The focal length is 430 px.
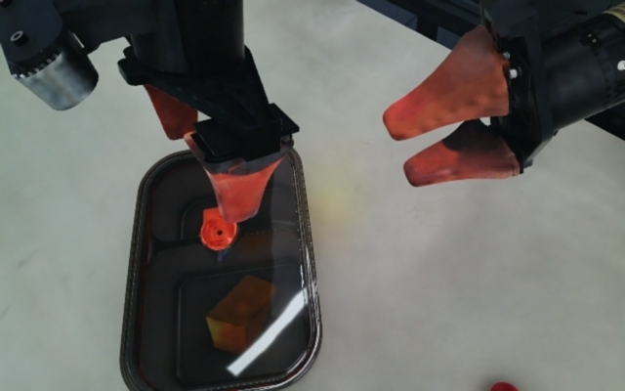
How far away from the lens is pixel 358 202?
43.9cm

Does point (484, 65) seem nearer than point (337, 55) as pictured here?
Yes

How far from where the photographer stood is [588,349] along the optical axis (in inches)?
13.58

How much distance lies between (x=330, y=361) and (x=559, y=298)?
0.201 m

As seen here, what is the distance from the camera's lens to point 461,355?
355 millimetres

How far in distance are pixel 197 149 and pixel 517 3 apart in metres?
0.179

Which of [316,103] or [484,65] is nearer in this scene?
[484,65]

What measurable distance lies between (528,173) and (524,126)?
0.152 m

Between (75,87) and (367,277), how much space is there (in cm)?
29.1

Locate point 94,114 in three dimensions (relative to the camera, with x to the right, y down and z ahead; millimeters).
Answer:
(-280, -103, 554)

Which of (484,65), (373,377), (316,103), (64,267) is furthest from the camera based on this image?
(316,103)

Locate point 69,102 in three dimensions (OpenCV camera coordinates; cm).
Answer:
(-10.3, -3.9, 18.2)

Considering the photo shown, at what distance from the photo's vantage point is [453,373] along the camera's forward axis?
0.349m

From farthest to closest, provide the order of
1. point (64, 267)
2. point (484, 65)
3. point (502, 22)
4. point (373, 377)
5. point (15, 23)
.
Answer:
point (64, 267), point (373, 377), point (484, 65), point (502, 22), point (15, 23)

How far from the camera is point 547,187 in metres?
0.420

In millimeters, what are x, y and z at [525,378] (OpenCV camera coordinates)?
(168, 144, 340)

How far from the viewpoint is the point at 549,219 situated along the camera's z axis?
1.323 feet

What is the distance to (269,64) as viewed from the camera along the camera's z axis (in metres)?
0.558

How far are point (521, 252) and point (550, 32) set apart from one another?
0.201 meters

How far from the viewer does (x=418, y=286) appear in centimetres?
38.8

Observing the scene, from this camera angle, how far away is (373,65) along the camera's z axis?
0.533 metres

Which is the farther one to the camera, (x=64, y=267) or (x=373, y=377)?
(x=64, y=267)
